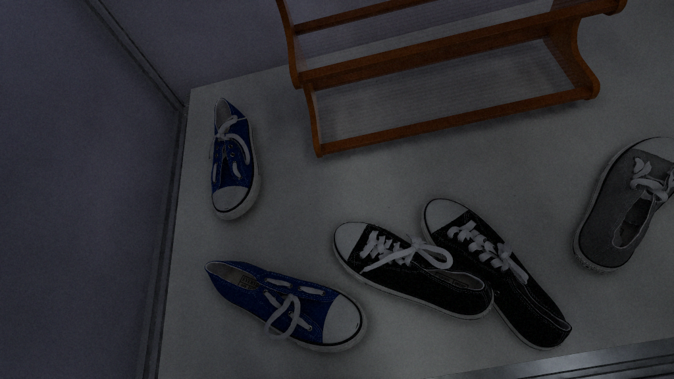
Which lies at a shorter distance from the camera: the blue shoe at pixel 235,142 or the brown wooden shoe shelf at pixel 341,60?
The brown wooden shoe shelf

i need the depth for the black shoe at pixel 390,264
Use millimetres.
490 millimeters

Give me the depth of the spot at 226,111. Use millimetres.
745 millimeters

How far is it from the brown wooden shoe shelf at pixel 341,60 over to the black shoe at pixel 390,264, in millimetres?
321 millimeters

